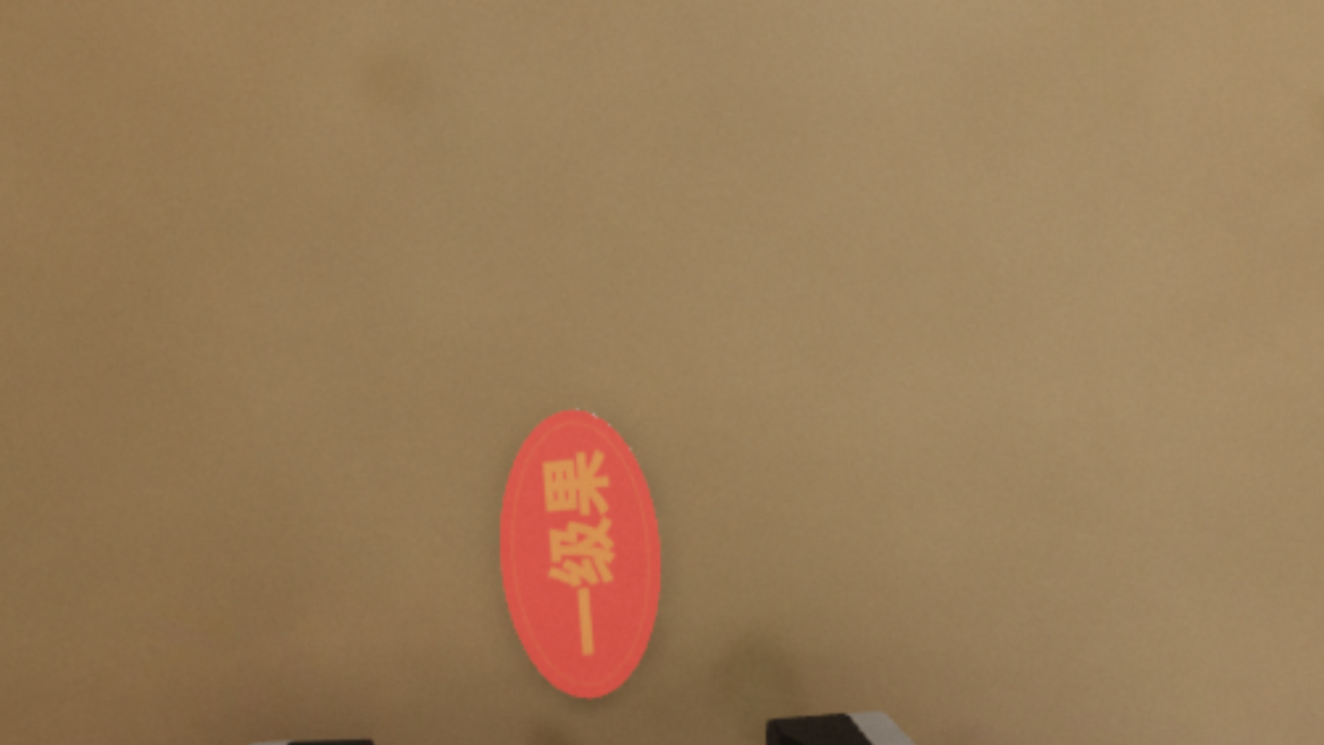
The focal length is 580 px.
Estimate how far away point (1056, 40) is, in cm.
13.6
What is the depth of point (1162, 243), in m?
0.13
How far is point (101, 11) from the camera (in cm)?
12.7
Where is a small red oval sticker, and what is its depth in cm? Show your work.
Location: (572, 498)
Edge pixels: (580, 410), (580, 697)
Size in the image = 697 - 410 = 287 px
Physical size ≈ 5.9 cm
Depth = focal length * physical size / size in the image = 580 * 5.9 / 287 = 11.9 cm
